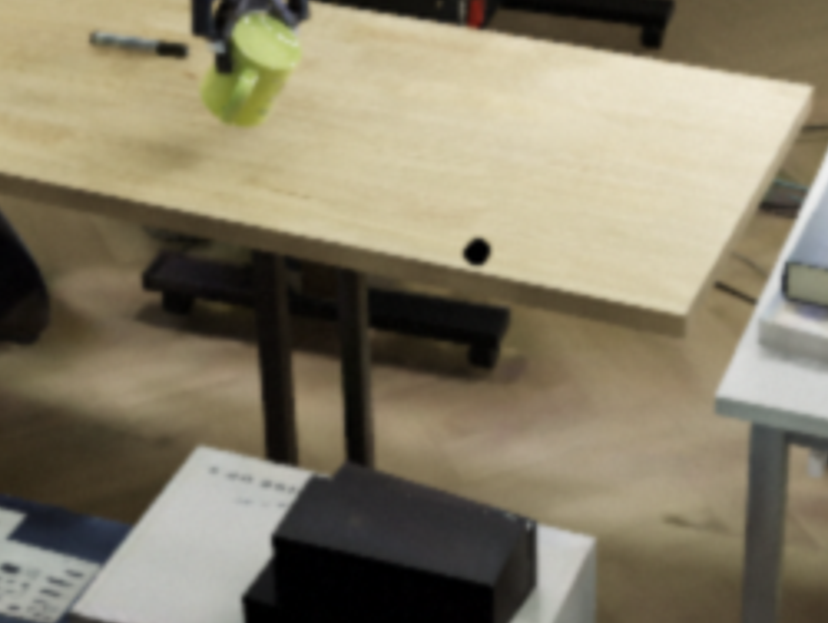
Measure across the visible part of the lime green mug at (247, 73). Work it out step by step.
Actual size ≈ 13.4 cm
Edges: (221, 122), (277, 21)
Size in pixels = √((277 − 221)² + (122 − 21)²) = 115 px
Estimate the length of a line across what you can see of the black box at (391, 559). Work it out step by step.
Actual size ≈ 22.3 cm
Edges: (275, 533), (526, 591)
Size in pixels = √((526 − 275)² + (591 − 533)²) = 258 px
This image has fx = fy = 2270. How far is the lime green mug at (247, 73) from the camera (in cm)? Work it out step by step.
Depth = focal length × actual size ÷ size in pixels = 2270 × 13.4 ÷ 115 = 264.5 cm
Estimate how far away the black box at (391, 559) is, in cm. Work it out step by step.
Depth = focal length × actual size ÷ size in pixels = 2270 × 22.3 ÷ 258 = 196.2 cm
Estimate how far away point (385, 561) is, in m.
1.913
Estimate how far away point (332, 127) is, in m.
2.603
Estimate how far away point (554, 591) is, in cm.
209.8
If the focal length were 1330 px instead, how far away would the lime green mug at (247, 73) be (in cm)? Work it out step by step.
Depth = focal length × actual size ÷ size in pixels = 1330 × 13.4 ÷ 115 = 155.0 cm
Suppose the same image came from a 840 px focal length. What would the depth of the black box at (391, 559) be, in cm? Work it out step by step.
Depth = focal length × actual size ÷ size in pixels = 840 × 22.3 ÷ 258 = 72.6 cm
